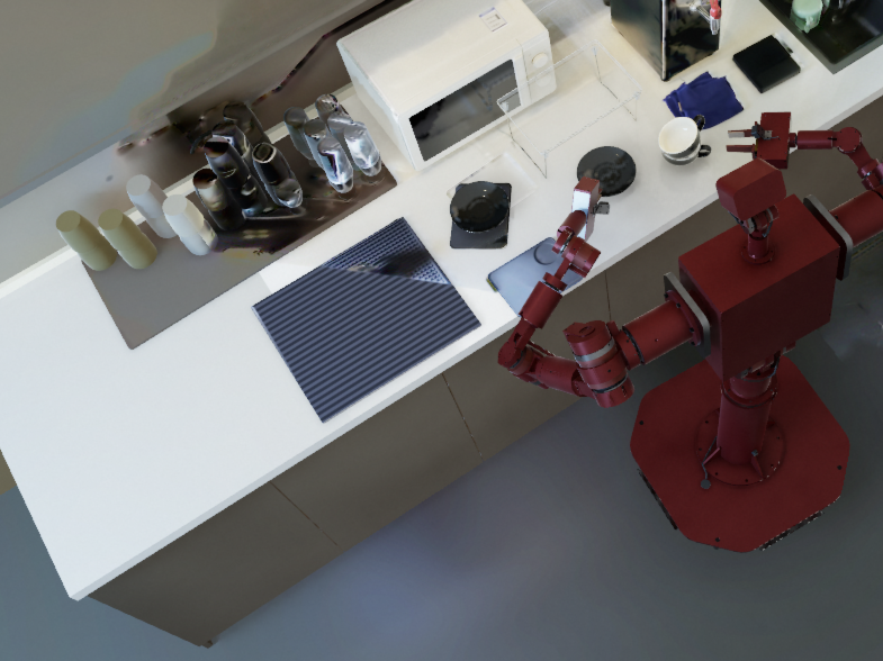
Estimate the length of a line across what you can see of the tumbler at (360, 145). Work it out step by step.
True size: about 12.7 cm
Edge pixels: (349, 123), (371, 166)
Size in the image = sqrt((371 - 349)^2 + (166 - 123)^2) = 48 px
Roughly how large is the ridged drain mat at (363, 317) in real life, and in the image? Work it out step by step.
True size: about 44.9 cm
Edge pixels: (287, 365), (441, 269)
Size in the image = sqrt((441 - 287)^2 + (365 - 269)^2) = 181 px
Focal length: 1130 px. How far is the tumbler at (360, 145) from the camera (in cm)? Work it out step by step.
Depth = focal length * true size / size in the image = 1130 * 12.7 / 48 = 299.0 cm
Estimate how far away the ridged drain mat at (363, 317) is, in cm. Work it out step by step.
Depth = focal length * true size / size in the image = 1130 * 44.9 / 181 = 280.3 cm
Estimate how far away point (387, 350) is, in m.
2.757
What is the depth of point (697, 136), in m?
2.818
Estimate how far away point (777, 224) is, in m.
2.327
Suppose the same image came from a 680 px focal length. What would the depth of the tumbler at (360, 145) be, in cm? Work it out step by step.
Depth = focal length * true size / size in the image = 680 * 12.7 / 48 = 179.9 cm
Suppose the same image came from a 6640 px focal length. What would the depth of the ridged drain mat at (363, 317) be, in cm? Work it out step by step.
Depth = focal length * true size / size in the image = 6640 * 44.9 / 181 = 1647.2 cm
